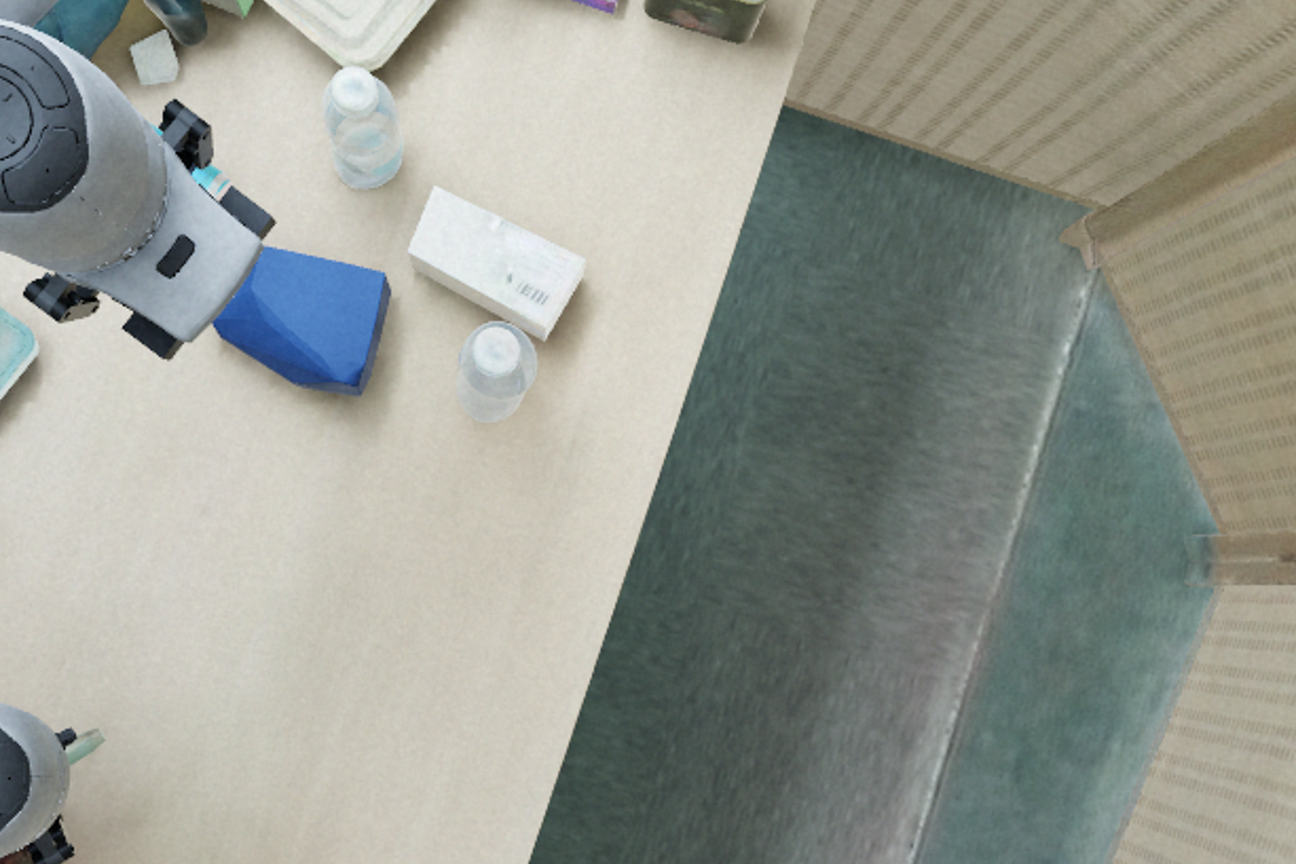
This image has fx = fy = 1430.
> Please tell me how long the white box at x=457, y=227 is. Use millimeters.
133
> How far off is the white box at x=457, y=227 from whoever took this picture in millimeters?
1117
